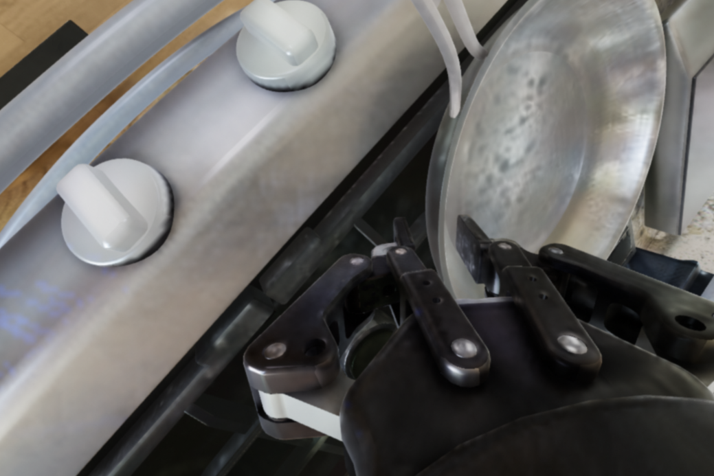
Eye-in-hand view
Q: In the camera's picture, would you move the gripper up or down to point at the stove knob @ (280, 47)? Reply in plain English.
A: Pointing the TCP at the stove knob @ (280, 47) means moving it in the image up.
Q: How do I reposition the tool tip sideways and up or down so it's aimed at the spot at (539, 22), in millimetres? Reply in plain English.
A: Lining the jaws up with the spot at (539, 22) requires a translation of 84 mm to the right and 118 mm up.
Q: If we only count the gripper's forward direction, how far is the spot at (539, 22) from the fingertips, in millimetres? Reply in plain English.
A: The forward distance from the fingertips along the approach axis to the spot at (539, 22) is 85 mm.
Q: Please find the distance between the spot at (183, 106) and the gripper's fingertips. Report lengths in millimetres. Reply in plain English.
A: The Euclidean distance from the gripper fingertips to the spot at (183, 106) is 160 mm.
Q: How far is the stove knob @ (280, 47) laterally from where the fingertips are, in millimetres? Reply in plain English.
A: In the left-right direction, the stove knob @ (280, 47) is displaced from the claw by 81 mm to the left.
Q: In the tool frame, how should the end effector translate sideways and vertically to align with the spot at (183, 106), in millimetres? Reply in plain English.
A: To line the gripper up with the spot at (183, 106) in its own frame, it should move 142 mm to the left and 65 mm up.
